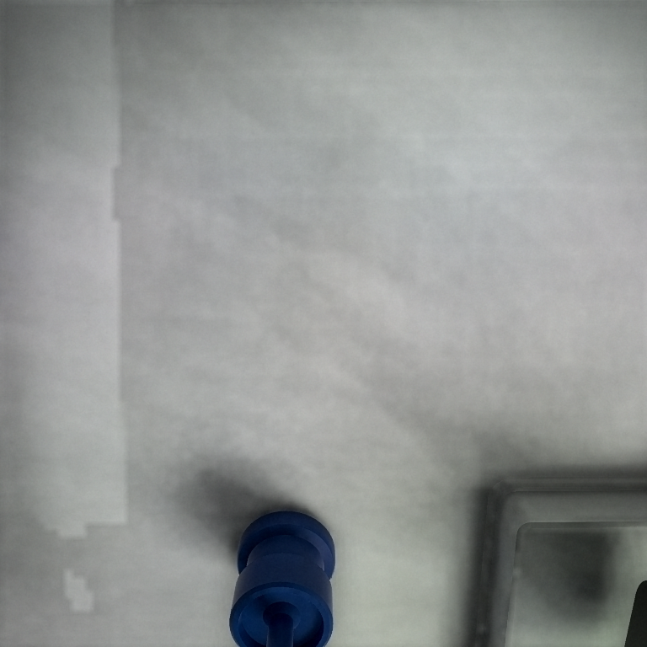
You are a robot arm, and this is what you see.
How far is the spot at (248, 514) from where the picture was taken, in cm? The depth is 9.0cm.
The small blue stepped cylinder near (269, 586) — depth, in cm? It's 7.6cm away.
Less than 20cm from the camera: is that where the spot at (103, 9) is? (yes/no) Yes
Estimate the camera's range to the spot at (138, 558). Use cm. Close to 9.3cm.
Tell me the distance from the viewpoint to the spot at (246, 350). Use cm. 8.2cm, roughly.
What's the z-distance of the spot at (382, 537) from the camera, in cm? Maybe 9.2cm.
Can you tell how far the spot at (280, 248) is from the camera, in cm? Roughly 7.8cm from the viewpoint.
